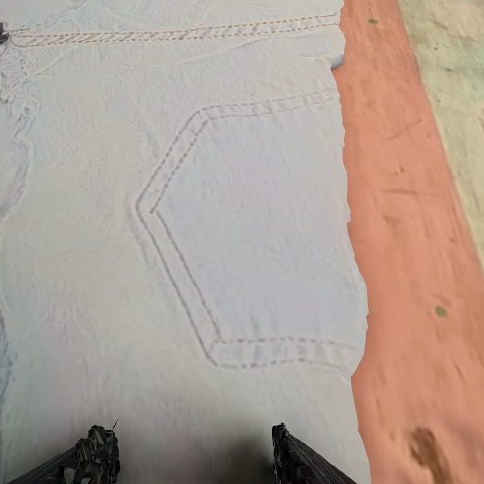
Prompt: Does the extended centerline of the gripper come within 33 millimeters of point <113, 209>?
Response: No

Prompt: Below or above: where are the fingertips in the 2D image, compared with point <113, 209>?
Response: The fingertips appear below point <113, 209> in the 2D image.

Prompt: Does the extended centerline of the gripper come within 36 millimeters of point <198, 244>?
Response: No

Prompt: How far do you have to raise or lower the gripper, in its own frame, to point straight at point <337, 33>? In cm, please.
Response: Go 15.9 centimeters up.

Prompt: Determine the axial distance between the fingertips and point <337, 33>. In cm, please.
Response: 8.0 centimeters along the approach axis.

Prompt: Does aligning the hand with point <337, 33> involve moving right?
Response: Yes

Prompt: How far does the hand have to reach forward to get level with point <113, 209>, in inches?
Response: 1.5 inches forward.

